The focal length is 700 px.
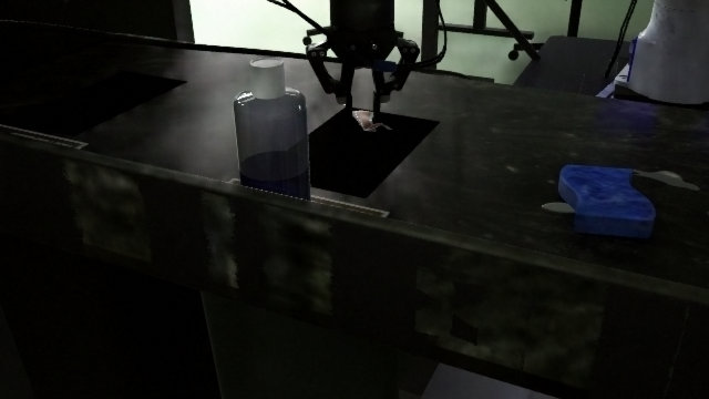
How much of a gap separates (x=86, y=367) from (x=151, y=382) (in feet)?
0.31

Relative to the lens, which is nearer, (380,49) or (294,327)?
(294,327)

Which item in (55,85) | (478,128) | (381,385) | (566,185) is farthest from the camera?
(55,85)

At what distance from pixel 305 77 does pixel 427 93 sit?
197mm

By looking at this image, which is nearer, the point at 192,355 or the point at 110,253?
the point at 110,253

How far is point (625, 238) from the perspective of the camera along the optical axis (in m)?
0.64

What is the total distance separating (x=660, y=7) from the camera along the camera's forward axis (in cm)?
107.8

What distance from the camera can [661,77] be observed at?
1098 millimetres

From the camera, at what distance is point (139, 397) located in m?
1.02

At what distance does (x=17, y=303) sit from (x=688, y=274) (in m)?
0.88

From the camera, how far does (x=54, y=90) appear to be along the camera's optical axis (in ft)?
3.37

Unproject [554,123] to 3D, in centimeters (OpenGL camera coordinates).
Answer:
(25.6, 9.7, -89.1)

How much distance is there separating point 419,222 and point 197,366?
2.030 feet

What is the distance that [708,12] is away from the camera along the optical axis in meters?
1.04

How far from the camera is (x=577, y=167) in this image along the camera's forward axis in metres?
0.73

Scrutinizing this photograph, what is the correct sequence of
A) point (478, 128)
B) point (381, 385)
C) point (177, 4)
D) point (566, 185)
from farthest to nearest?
point (177, 4)
point (478, 128)
point (381, 385)
point (566, 185)

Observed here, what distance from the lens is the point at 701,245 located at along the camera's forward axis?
2.073 ft

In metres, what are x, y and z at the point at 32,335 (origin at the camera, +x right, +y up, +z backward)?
(-0.475, -0.200, -1.028)

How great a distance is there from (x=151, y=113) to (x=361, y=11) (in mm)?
339

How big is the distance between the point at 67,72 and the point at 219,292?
684 mm

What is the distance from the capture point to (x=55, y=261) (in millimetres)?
911

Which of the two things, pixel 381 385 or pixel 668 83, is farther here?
pixel 668 83

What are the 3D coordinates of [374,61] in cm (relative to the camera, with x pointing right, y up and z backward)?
(2.3, 15.4, -77.8)
